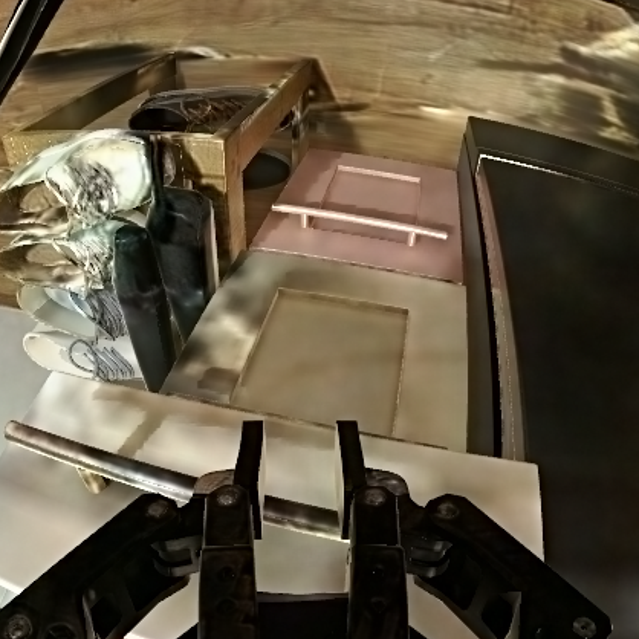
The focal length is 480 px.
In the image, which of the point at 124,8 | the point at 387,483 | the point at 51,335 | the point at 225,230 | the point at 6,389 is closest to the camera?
the point at 387,483

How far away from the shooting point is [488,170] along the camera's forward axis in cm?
53.0

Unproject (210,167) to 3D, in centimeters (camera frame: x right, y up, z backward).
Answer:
(-10.0, 14.3, -42.7)

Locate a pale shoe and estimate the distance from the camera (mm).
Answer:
[66, 194], 403 mm

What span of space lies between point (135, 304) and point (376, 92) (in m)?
0.566

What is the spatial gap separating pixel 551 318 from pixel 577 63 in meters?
0.585

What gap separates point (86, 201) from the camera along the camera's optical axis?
41.0 centimetres

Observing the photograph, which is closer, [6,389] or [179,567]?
[179,567]

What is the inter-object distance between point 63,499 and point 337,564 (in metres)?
0.118

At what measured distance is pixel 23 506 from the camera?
0.550 feet

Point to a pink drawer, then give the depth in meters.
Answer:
[411,227], 0.528 meters

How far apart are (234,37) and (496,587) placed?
0.873m

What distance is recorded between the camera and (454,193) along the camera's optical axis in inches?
26.05

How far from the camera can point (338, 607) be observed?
8.8 cm

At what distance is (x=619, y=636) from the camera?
0.163m

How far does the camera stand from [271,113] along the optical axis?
1.820 ft

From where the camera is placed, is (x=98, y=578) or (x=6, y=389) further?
(x=6, y=389)

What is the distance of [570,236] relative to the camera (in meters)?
0.430

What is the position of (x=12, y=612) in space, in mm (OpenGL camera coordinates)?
(-64, -60, -73)
